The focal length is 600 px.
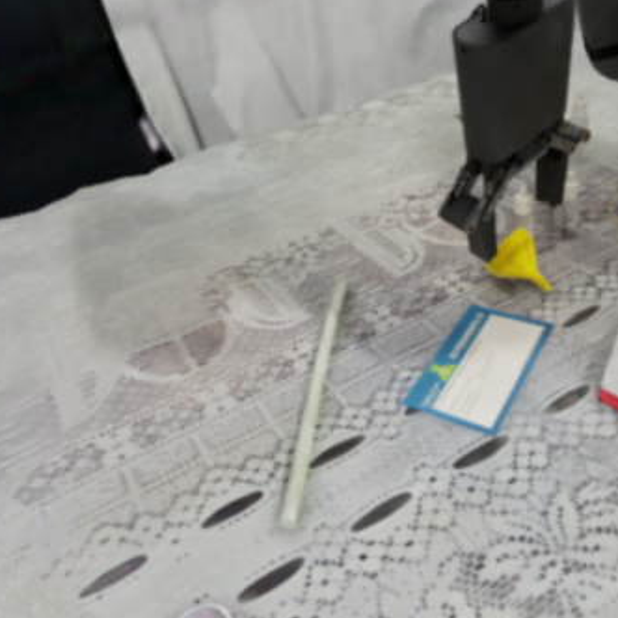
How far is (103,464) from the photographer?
494 mm

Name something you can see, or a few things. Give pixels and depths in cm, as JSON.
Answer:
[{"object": "pale green straw", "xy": [293, 503], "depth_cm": 41.3}, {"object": "blue white card", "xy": [497, 362], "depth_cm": 49.7}, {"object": "yellow funnel", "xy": [514, 248], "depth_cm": 55.2}]

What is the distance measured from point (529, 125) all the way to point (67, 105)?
84.8 cm

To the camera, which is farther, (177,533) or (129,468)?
(129,468)

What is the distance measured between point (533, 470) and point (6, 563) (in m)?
0.374

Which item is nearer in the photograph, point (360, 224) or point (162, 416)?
point (162, 416)

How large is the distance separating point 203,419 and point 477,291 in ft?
0.937

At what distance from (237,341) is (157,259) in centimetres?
21.3

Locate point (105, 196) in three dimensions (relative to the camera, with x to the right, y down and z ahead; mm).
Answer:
(-297, -165, 926)

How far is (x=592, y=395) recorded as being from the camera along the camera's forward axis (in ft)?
1.479

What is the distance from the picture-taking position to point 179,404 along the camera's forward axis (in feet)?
1.747

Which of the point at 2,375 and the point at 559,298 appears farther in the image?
the point at 2,375

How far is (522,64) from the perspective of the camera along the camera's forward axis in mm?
400

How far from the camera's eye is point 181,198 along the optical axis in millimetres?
876

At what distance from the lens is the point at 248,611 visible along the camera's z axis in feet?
1.218

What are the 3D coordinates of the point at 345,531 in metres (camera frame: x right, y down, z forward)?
(0.026, 0.150, 0.401)

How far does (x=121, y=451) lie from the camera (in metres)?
0.501

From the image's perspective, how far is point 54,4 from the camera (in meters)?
0.991
